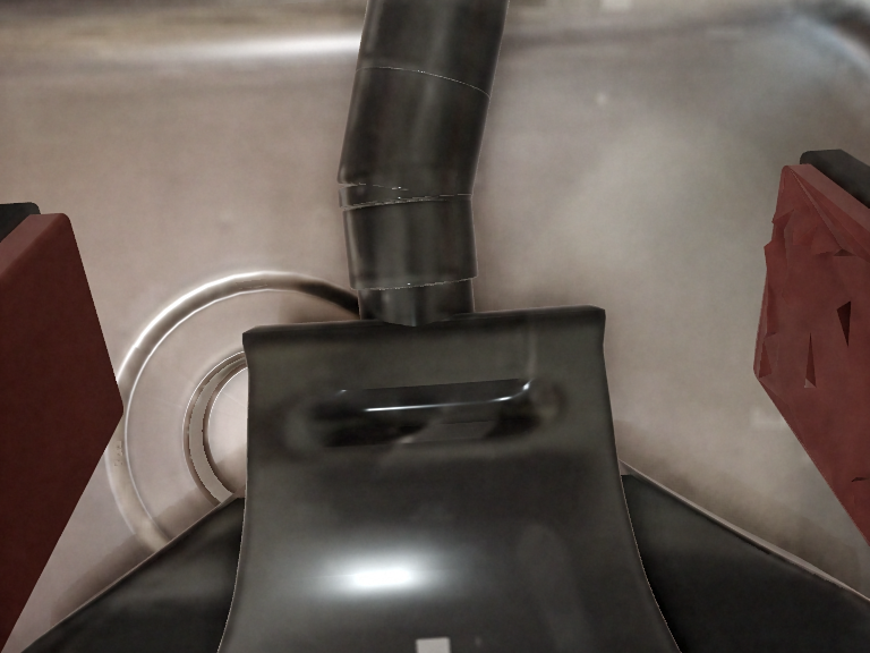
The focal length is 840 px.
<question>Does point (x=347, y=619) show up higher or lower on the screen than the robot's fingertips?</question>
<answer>lower</answer>
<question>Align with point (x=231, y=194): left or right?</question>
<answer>left</answer>
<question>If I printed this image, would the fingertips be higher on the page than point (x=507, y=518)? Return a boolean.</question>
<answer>true</answer>
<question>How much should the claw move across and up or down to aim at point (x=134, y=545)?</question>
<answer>9.2 cm left, then 15.8 cm down</answer>
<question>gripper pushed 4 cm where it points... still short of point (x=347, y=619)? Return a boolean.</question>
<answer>true</answer>
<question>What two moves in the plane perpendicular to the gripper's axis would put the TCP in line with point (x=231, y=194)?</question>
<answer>5.9 cm left, then 5.9 cm down</answer>
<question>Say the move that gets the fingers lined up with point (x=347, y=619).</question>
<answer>1.9 cm left, then 13.5 cm down</answer>
